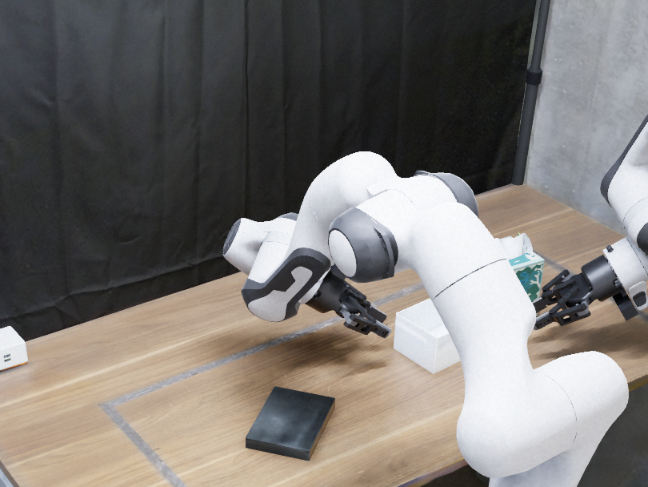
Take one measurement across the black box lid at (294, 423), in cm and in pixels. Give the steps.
True size ≈ 11.9 cm
Edge pixels: (257, 416), (324, 430)
Apparent size = √((324 − 257)² + (430 − 416)²) = 68 px
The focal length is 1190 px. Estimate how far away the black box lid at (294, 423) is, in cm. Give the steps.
Depth = focal length × true size / apparent size = 1190 × 11.9 / 68 = 208.2 cm
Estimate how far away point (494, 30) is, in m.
2.570
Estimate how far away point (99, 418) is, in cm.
209.0
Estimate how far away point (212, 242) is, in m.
2.431
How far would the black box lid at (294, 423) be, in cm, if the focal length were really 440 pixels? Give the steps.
Depth = focal length × true size / apparent size = 440 × 11.9 / 68 = 77.0 cm
